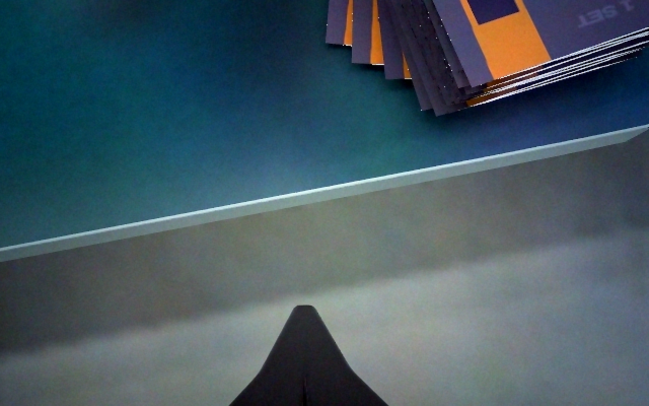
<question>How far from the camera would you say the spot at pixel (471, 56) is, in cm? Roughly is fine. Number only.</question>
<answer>26</answer>
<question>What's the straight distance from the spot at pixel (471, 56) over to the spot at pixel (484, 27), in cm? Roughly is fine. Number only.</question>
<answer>2</answer>
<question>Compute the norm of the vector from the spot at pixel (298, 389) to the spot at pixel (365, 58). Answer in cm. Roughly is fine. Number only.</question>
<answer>29</answer>
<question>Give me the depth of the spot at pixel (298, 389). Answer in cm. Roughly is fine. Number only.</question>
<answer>7</answer>
